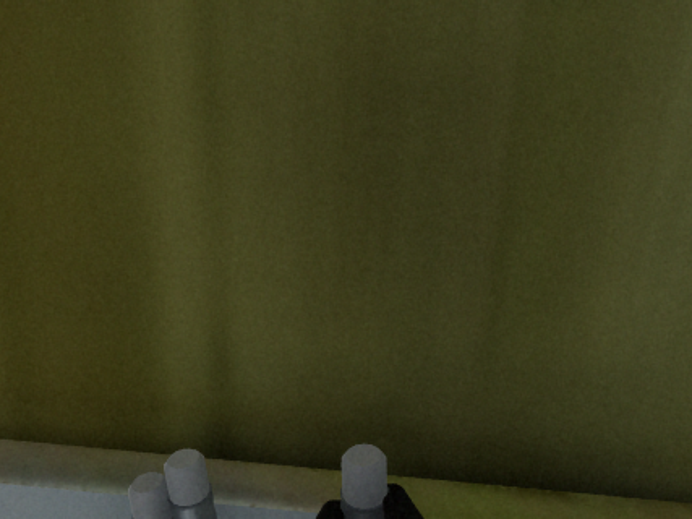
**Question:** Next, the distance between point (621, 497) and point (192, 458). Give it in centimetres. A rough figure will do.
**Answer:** 8 cm.

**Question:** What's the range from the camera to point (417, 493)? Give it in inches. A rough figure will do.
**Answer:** 5 in.

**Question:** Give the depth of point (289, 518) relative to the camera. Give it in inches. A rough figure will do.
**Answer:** 5 in.

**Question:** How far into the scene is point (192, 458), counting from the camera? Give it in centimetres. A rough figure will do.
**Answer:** 11 cm.

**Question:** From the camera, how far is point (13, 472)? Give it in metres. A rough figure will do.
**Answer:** 0.12 m.

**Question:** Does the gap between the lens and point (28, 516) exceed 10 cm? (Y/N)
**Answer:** Y.

